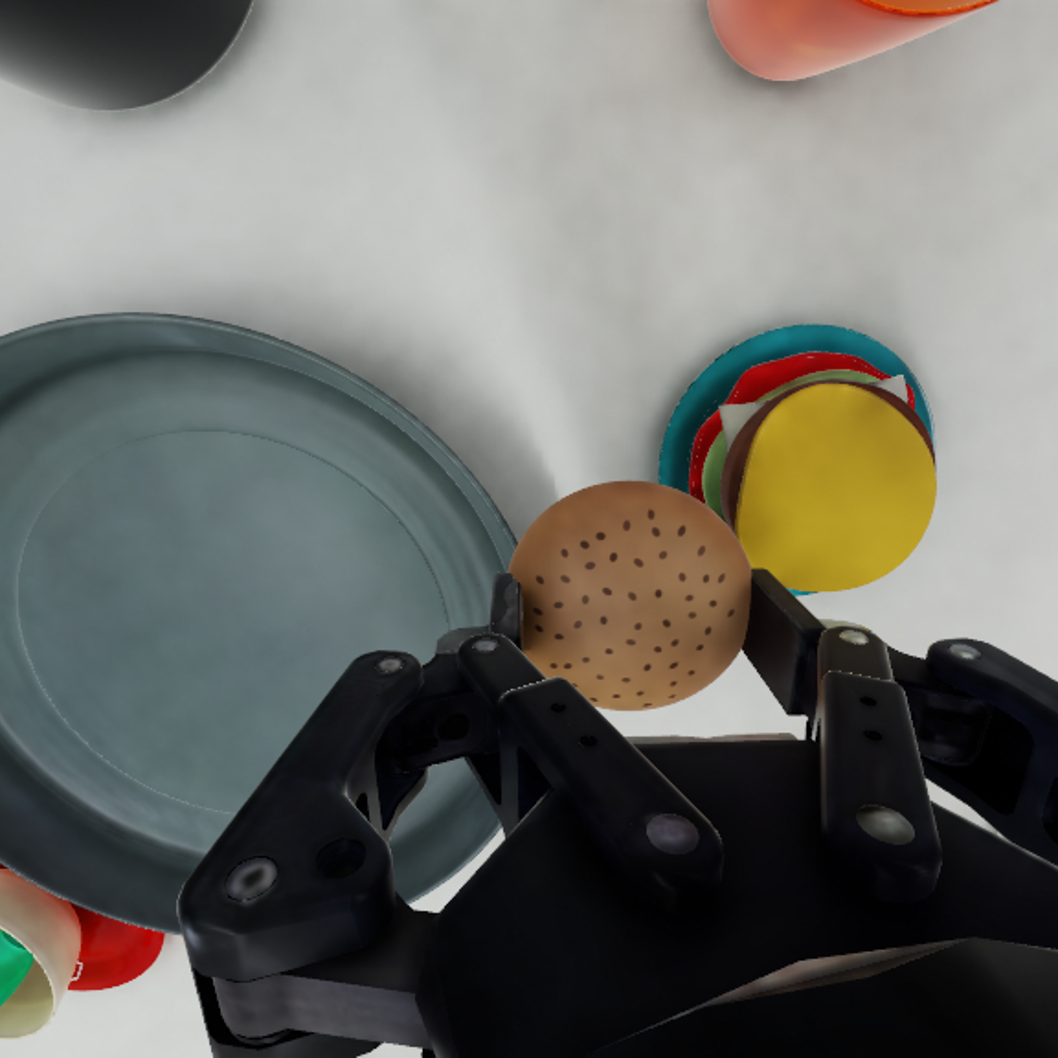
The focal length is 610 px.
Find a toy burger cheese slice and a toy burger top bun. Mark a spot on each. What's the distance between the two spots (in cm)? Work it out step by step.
Toy burger cheese slice: at (812, 460), depth ≈ 18.4 cm
Toy burger top bun: at (641, 561), depth ≈ 14.6 cm
Gap across the image ≈ 6.5 cm
Depth gap = 18.4 - 14.6 = 3.8 cm
Total distance = √(gap across the image² + depth gap²) = √(6.5² + 3.8²) = 7.5 cm
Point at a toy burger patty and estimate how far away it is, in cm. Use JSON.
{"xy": [742, 447], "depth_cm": 18.8}
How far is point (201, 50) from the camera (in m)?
0.17
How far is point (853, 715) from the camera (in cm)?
9.2
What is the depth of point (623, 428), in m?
0.23
